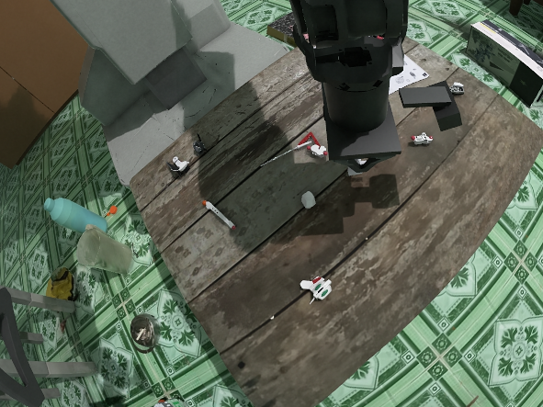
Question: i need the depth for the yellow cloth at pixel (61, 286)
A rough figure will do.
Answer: 78 cm

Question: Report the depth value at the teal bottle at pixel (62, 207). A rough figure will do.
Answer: 69 cm

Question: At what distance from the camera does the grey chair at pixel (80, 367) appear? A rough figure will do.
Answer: 61 cm

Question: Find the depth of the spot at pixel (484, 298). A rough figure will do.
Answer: 48 cm

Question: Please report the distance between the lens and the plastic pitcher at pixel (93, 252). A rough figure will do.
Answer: 73 cm

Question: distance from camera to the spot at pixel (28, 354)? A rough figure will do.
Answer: 78 cm

